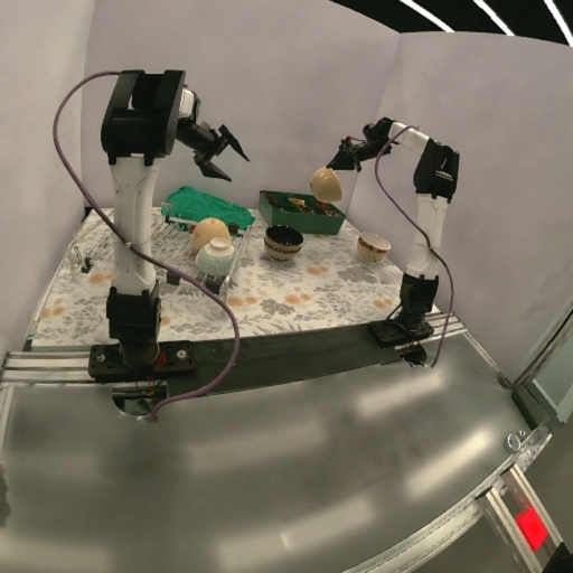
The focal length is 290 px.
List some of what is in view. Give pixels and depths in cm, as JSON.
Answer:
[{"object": "tan bowl", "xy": [328, 188], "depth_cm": 78.5}, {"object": "green compartment box", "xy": [328, 225], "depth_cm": 108.3}, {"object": "patterned bowl", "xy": [275, 256], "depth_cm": 81.8}, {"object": "pale green bowl", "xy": [214, 259], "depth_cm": 65.4}]

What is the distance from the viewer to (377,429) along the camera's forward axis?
470 millimetres

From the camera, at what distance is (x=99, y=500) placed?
26.3cm

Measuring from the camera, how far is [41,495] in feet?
0.75

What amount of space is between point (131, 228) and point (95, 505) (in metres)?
0.39

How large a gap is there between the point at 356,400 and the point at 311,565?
320mm

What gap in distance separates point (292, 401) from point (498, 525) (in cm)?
47.7

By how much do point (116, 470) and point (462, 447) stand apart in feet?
2.05

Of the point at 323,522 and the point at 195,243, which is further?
the point at 195,243

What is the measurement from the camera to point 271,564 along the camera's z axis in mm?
255

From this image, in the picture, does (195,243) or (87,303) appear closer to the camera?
(87,303)

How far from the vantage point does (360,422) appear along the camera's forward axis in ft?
1.57

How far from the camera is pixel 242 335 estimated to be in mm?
593

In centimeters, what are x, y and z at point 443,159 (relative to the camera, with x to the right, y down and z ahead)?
(37.5, -30.3, 57.4)

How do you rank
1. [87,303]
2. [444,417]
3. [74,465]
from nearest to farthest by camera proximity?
[74,465] < [444,417] < [87,303]

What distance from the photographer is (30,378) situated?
36.8cm

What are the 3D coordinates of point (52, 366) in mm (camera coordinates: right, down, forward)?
(-444, 152, 407)

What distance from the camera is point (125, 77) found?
0.884 feet
